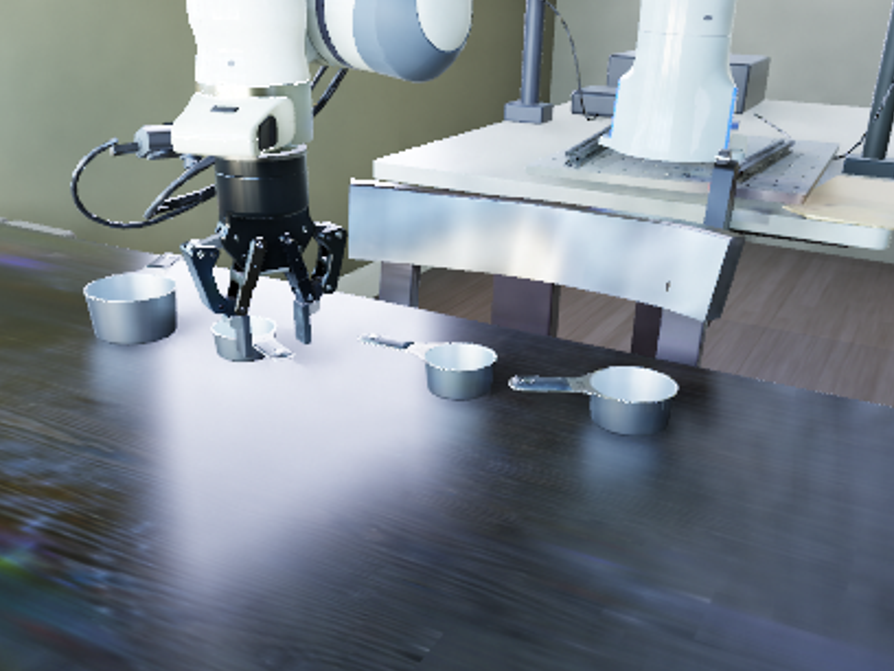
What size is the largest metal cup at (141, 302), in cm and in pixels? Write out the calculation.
Physical size ≈ 8.1 cm
Endpoints: (92, 316), (177, 293)
Size in pixels = sqrt((177 - 92)^2 + (316 - 293)^2) = 88 px
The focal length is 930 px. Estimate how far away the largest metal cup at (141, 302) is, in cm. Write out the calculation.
Depth = focal length * physical size / size in pixels = 930 * 8.1 / 88 = 85.6 cm
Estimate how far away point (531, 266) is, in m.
1.033
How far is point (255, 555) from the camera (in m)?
0.590
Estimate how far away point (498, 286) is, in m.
1.361
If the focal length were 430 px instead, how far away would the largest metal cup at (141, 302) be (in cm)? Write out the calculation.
Depth = focal length * physical size / size in pixels = 430 * 8.1 / 88 = 39.6 cm
